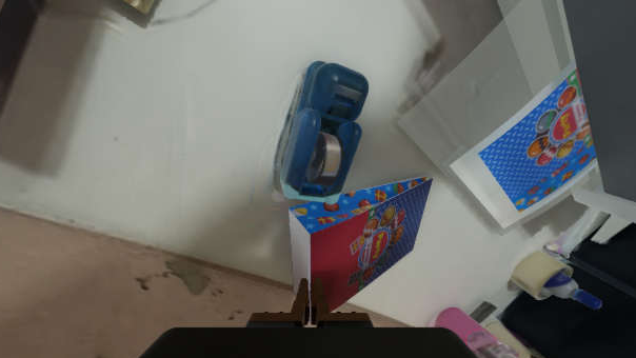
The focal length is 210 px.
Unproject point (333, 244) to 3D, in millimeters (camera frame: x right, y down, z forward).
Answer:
(14, 59, 192)

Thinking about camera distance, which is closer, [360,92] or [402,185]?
[360,92]

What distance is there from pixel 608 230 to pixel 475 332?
395 millimetres

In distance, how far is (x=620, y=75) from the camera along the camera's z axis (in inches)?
7.76

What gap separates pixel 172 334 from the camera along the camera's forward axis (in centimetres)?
9.0

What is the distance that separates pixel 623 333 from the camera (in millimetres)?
420

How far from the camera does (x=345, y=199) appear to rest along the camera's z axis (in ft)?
0.754

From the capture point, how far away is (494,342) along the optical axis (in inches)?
15.17

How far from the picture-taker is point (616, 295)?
1.467 feet

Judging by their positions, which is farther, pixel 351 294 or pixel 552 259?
pixel 552 259

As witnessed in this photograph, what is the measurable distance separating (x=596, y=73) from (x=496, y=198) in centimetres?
17.0

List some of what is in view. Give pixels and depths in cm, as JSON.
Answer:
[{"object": "blue tape dispenser", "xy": [338, 93], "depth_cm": 15.6}, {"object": "beige tape roll", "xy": [528, 279], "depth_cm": 45.5}, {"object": "translucent rectangular sheet", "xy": [471, 115], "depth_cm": 23.1}, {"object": "blue party-patterned rectangle", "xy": [516, 190], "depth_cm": 31.1}, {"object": "small glue bottle", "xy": [562, 290], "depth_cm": 42.0}]

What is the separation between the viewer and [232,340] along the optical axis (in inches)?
3.43

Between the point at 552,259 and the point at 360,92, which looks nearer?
the point at 360,92

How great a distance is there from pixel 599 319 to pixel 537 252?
0.170 m

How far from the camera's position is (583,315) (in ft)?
1.526

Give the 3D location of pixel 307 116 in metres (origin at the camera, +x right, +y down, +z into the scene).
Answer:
(-0.007, -0.049, 0.162)

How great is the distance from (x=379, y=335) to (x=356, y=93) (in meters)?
0.149
